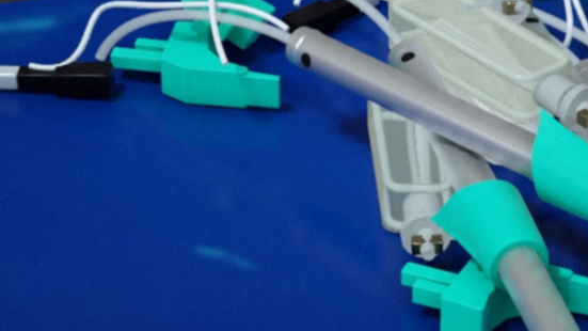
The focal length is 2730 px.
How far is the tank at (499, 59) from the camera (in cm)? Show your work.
Real size ≈ 1.9 cm
Endpoints: (476, 99), (520, 24)
Size in pixels = √((520 − 476)² + (99 − 24)²) = 87 px
Depth = focal length × real size ÷ size in pixels = 2730 × 1.9 ÷ 87 = 59.6 cm
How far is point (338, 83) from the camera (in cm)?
58.6
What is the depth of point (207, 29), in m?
0.622
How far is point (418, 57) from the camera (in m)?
0.597
